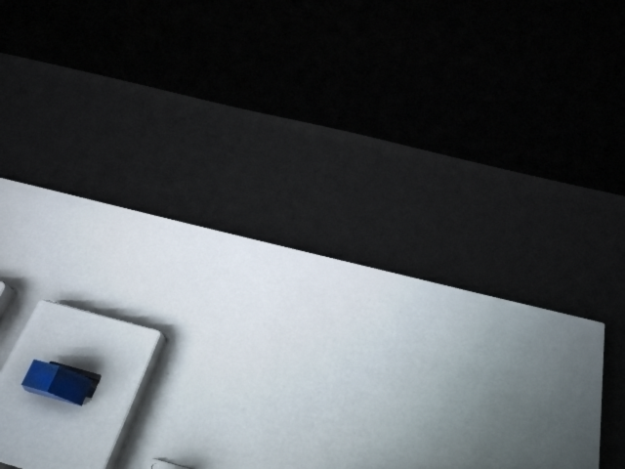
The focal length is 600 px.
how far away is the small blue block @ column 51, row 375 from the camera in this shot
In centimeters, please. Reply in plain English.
Looking through the camera, the small blue block @ column 51, row 375 is about 19.5 cm away.
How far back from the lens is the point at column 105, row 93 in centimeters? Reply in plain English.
The picture puts the point at column 105, row 93 at a depth of 29.7 cm.
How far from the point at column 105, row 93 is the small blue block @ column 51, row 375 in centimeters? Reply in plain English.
The actual distance between the small blue block @ column 51, row 375 and the point at column 105, row 93 is close to 15.6 cm.
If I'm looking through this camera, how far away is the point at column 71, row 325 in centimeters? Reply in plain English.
Relative to the camera, the point at column 71, row 325 sits at a depth of 22.1 cm.
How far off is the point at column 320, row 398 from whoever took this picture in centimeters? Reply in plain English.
The point at column 320, row 398 has a depth from the camera of 21.7 cm.
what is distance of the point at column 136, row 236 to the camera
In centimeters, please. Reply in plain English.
The point at column 136, row 236 has a depth from the camera of 25.0 cm.
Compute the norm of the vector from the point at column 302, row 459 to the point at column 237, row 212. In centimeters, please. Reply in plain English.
The vector from the point at column 302, row 459 to the point at column 237, row 212 has a length of 10.8 cm.
